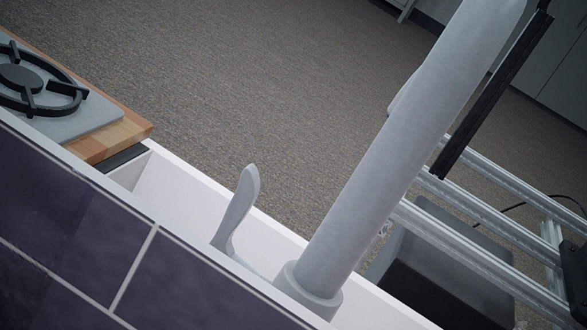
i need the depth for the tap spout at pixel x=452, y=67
about 12.6 inches
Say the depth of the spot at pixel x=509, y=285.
about 29.4 inches
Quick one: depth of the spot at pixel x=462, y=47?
about 12.5 inches
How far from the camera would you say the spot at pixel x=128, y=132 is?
about 22.9 inches
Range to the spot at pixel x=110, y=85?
about 78.0 inches
